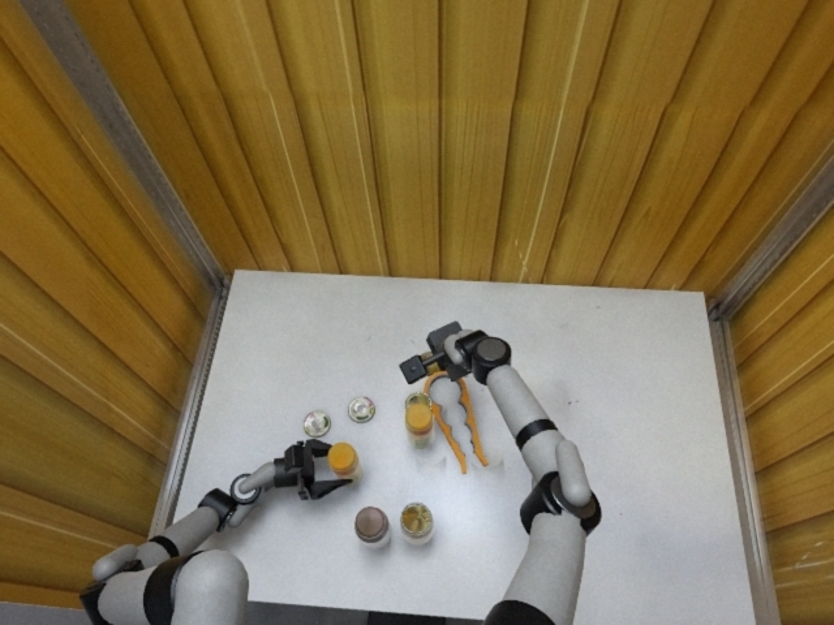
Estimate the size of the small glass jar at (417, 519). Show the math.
Physical size ≈ 8.1 cm
Endpoints: (417, 502), (417, 545)
Apparent size = 545 − 502 = 43 px
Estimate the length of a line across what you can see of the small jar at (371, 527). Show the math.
Physical size ≈ 6.2 cm
Endpoints: (357, 535), (388, 520)
Apparent size = √((388 − 357)² + (535 − 520)²) = 34 px
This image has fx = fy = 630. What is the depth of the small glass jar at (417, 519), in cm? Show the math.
Distance from the camera = focal length × physical size ÷ apparent size = 630 × 8.1 ÷ 43 = 118.7 cm
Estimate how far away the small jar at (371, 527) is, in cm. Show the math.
Distance from the camera = focal length × physical size ÷ apparent size = 630 × 6.2 ÷ 34 = 114.9 cm
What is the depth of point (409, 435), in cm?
123.4
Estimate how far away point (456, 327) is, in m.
1.197
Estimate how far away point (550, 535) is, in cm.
74.4
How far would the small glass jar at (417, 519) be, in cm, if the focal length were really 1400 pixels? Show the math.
Distance from the camera = focal length × physical size ÷ apparent size = 1400 × 8.1 ÷ 43 = 263.7 cm
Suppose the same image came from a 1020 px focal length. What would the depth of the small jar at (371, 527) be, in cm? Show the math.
Distance from the camera = focal length × physical size ÷ apparent size = 1020 × 6.2 ÷ 34 = 186.0 cm
